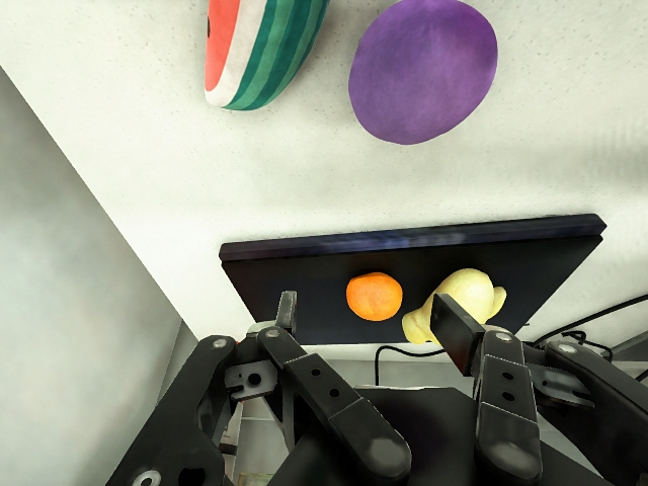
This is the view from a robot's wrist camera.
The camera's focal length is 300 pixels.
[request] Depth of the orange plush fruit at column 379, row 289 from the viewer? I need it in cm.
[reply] About 28.3 centimetres
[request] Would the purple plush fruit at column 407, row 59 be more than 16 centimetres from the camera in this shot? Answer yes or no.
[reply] No
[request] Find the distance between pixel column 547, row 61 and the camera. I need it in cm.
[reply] About 18.6 centimetres
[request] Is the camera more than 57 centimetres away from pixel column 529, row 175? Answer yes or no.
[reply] No
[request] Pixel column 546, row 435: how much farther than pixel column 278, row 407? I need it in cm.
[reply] About 42.7 centimetres
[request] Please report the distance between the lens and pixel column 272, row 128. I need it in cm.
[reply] About 20.9 centimetres
